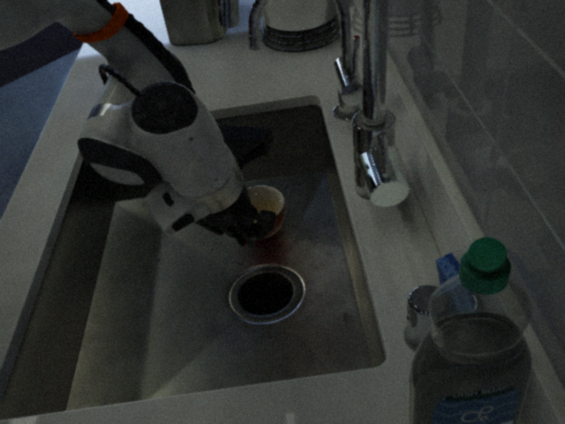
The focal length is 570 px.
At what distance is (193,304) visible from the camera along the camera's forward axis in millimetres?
886

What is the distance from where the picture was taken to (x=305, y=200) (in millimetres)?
1039

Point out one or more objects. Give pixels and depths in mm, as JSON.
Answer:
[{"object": "paper towel stand", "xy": [299, 37], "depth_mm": 1110}]

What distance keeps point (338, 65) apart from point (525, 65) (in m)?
0.51

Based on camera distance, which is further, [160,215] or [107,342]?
[107,342]

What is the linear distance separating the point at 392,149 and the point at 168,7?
68.6 centimetres

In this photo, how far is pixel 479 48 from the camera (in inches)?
18.84

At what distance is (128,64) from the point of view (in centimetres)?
69.2

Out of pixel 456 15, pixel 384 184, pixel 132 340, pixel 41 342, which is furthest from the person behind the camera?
pixel 132 340

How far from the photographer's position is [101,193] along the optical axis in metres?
1.03

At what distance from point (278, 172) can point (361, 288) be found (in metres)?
0.41

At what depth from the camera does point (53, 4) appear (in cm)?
55.6

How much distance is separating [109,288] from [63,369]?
0.18 metres

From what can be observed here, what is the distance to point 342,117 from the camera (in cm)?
91.4

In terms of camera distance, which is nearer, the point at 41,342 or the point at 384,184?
the point at 384,184

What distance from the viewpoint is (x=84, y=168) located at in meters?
0.96

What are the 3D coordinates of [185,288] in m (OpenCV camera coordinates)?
(-0.156, 0.123, 0.913)

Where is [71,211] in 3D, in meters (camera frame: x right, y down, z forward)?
(-0.328, -0.001, 0.879)
